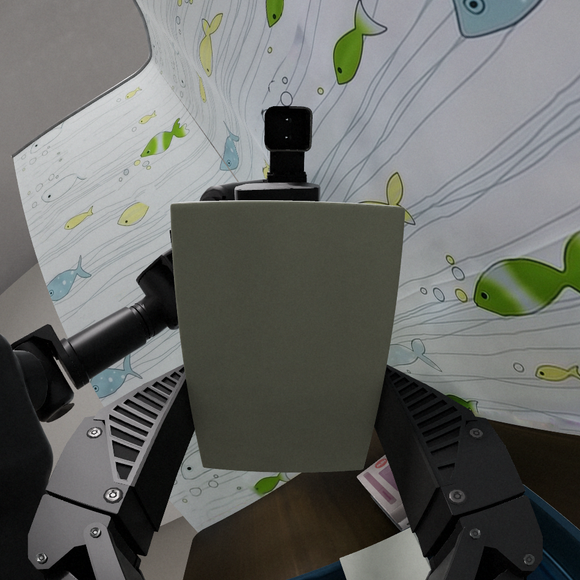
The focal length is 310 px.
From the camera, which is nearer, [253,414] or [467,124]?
[253,414]

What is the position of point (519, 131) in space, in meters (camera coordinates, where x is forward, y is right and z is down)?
(0.161, 0.166, -0.112)

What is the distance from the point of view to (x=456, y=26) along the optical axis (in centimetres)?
14.2

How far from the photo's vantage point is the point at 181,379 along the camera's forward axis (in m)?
0.11

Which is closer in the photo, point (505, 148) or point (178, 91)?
point (505, 148)

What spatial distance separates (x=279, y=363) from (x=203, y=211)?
58 millimetres

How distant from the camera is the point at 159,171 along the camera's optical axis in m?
0.71

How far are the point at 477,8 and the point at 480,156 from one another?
118mm

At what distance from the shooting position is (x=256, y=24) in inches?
11.73

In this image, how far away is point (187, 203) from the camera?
0.09 m

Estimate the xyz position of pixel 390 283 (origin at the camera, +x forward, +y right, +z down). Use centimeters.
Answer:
(10.1, 3.4, -0.2)

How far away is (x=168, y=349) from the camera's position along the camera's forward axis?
0.65 metres

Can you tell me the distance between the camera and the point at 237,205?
3.65 inches

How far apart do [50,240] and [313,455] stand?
2.792ft

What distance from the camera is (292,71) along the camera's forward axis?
0.31 meters

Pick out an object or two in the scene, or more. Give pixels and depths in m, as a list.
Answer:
- pale grey-green box (315, 375): 0.111 m

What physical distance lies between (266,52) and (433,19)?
0.24 metres

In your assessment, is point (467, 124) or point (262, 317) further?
point (467, 124)
